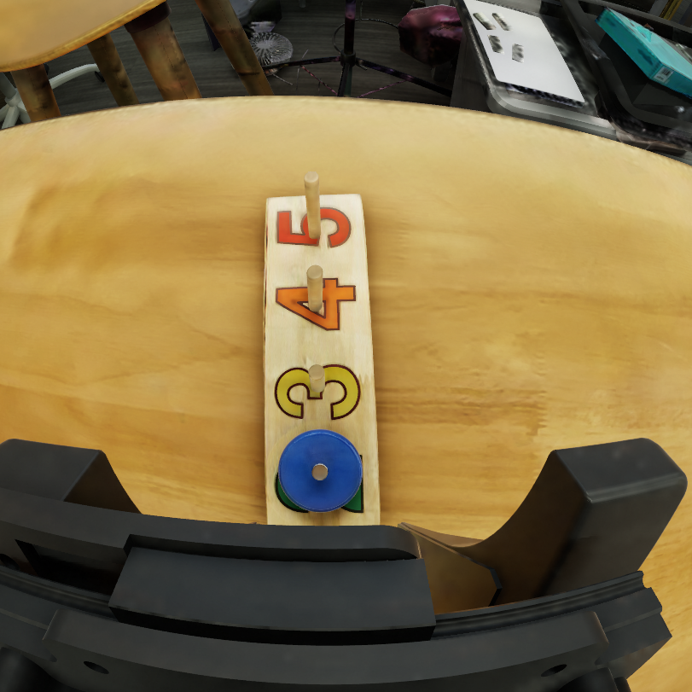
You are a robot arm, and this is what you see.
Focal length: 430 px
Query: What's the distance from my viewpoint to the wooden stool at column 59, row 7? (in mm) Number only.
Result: 274
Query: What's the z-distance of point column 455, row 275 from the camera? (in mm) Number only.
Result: 236
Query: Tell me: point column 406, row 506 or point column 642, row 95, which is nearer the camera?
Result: point column 406, row 506
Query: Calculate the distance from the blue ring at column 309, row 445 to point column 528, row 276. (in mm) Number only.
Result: 159
